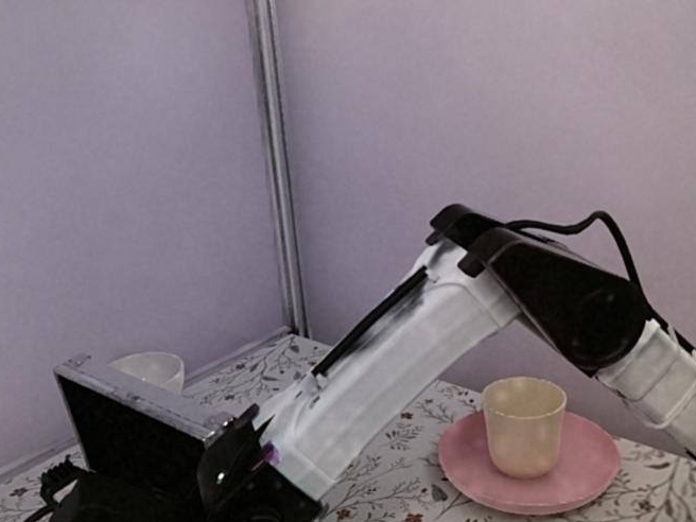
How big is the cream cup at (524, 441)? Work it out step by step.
True span ≈ 11.4 cm
Endpoints: (524, 376), (524, 477)
Span in the image = 477 - 376 = 101 px
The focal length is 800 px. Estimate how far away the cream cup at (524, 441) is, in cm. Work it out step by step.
Depth = focal length * true span / span in the image = 800 * 11.4 / 101 = 90.3 cm
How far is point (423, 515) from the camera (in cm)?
84.1
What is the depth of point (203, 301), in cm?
123.5
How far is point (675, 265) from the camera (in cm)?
87.9
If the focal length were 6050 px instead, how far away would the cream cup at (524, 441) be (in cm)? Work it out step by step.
Depth = focal length * true span / span in the image = 6050 * 11.4 / 101 = 682.9 cm
